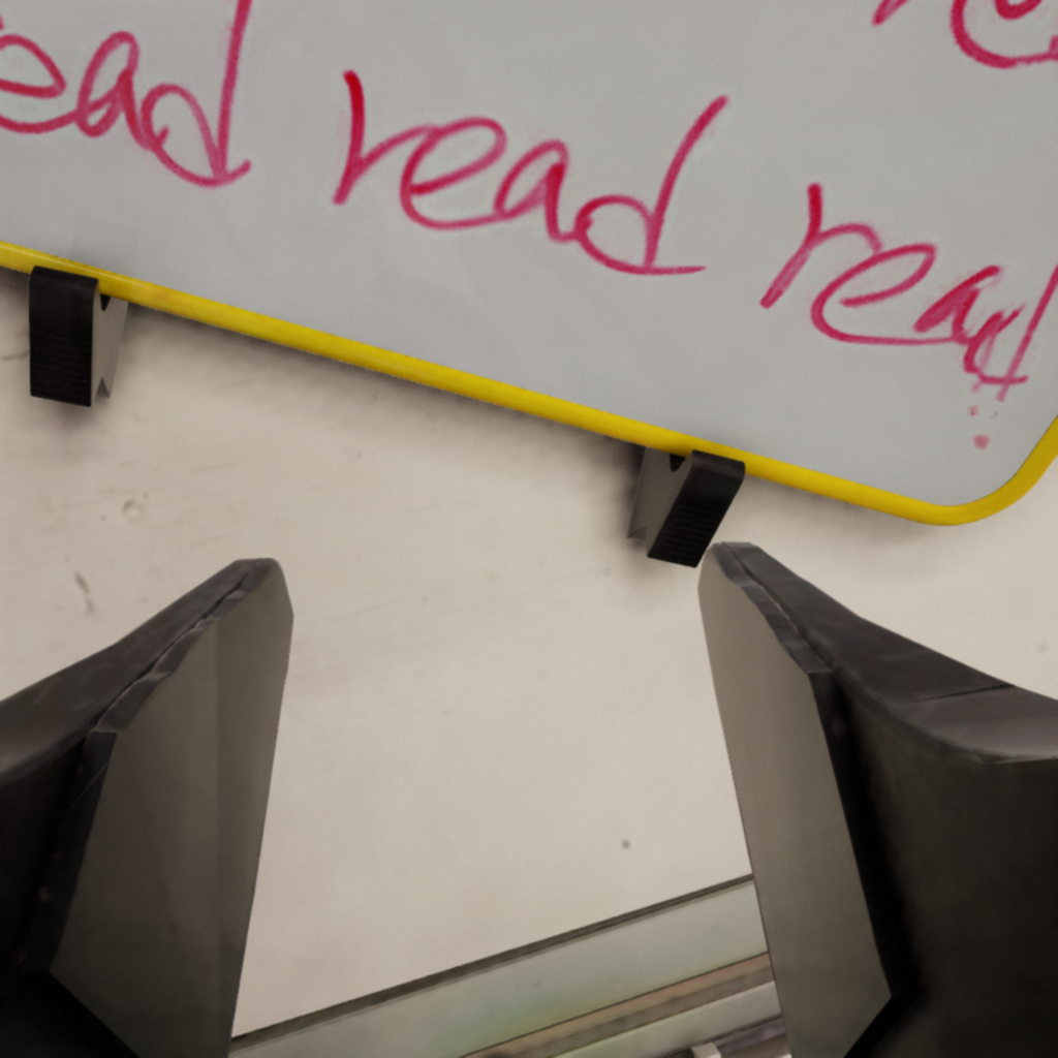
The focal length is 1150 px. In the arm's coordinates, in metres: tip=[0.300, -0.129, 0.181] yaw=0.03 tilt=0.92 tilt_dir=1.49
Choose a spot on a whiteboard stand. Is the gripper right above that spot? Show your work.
Whiteboard stand: pixel (84, 318)
Spot straight below the gripper: (414, 521)
Offset right in the picture: about -0.070 m
Offset up in the picture: about 0.046 m
Picture right, in the arm's axes = (cos(yaw), sin(yaw)) = (cos(0.03), sin(0.03)) = (1.000, 0.030)
Picture up, in the arm's axes = (-sin(yaw), cos(yaw)) = (-0.030, 1.000)
Move = offset right * picture right + offset up * picture up = -0.070 * (1.000, 0.030) + 0.046 * (-0.030, 1.000) = (-0.071, 0.044) m
Target = tip + move = (0.300, -0.129) + (-0.071, 0.044) = (0.229, -0.085) m
Length of the move = sqrt((-0.071)^2 + 0.044^2) = 0.084 m
Lined up (within 0.02 m)? 0.084 >= 0.02, so no
